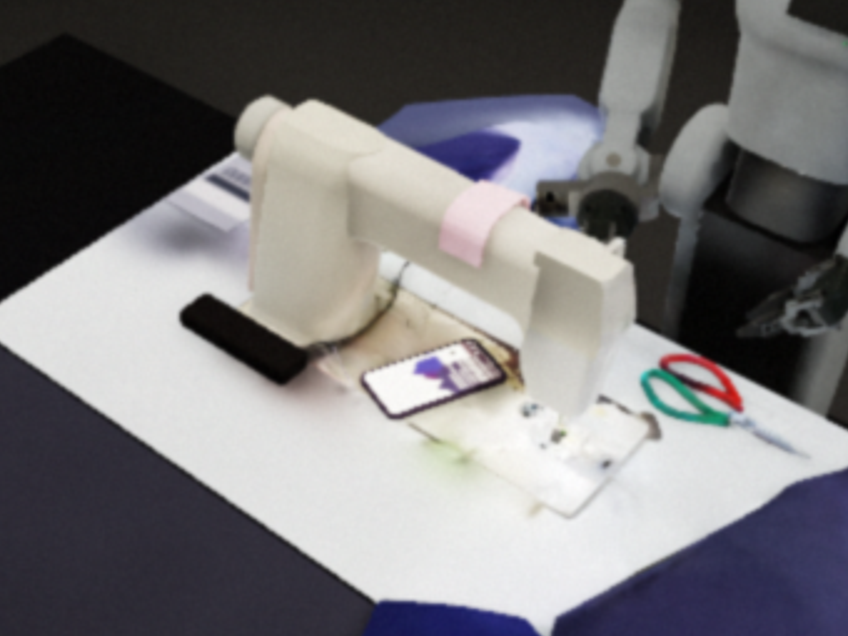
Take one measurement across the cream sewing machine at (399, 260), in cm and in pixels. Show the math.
Physical span ≈ 46.4 cm
Endpoints: (252, 172), (605, 383)
Span in the image = √((605 - 252)² + (383 - 172)²) = 411 px
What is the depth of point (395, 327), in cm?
170.1
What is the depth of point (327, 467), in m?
1.53
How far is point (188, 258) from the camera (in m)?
1.80
